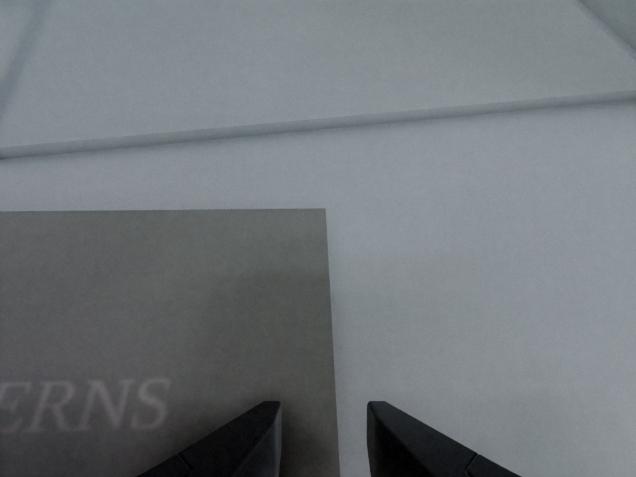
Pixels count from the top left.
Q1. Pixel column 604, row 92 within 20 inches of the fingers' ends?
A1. yes

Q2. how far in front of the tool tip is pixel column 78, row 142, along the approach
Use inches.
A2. approx. 5 inches

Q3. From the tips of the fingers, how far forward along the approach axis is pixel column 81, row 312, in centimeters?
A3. approx. 3 centimeters

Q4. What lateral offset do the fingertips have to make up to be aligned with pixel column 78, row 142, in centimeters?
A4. left: 12 centimeters

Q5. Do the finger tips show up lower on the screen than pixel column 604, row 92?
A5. yes

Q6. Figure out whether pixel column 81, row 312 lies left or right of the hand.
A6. left

